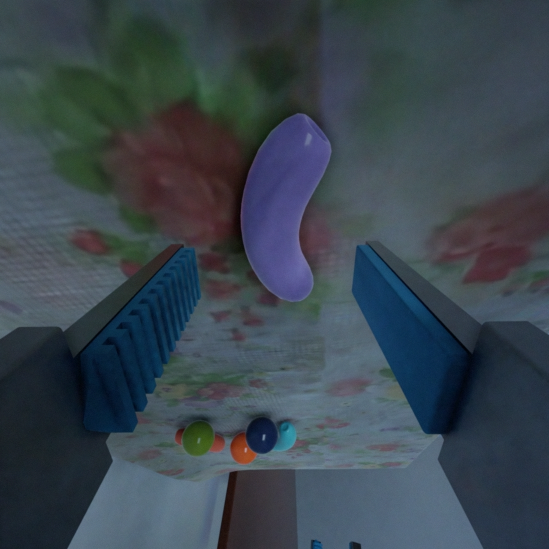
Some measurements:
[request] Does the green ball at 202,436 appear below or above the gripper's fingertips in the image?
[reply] below
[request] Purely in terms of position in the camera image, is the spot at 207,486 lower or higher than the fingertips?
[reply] lower
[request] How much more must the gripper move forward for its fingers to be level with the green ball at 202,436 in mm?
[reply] 111
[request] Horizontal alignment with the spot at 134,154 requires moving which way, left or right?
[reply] left
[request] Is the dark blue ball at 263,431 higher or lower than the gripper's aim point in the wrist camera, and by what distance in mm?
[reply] down: 212
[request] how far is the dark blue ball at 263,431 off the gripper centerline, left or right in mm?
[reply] left: 11
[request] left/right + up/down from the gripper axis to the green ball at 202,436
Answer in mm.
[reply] left: 72; down: 226
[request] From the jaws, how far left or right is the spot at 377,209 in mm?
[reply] right: 37
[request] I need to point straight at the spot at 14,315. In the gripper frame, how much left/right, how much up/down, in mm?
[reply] left: 138; down: 48
